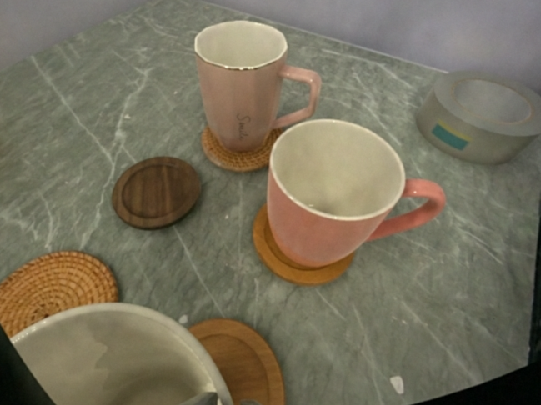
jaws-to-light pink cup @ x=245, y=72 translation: right 8 mm, up 124 mm and forward 166 mm
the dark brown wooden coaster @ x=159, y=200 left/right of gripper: left
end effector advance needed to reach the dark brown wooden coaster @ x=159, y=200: 202 mm
